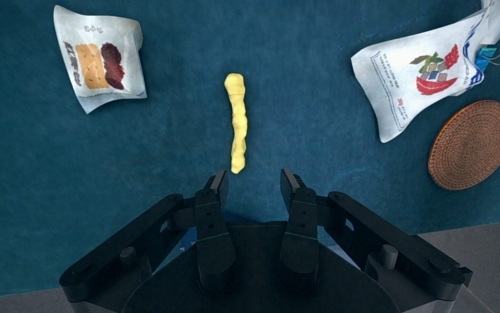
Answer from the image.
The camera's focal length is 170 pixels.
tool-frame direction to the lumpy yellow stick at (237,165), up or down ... down
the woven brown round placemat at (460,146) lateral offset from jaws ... 0.352m right
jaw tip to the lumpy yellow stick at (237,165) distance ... 0.103m
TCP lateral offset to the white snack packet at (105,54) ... 0.153m left
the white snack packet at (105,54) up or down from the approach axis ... up
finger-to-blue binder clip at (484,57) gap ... 0.346m
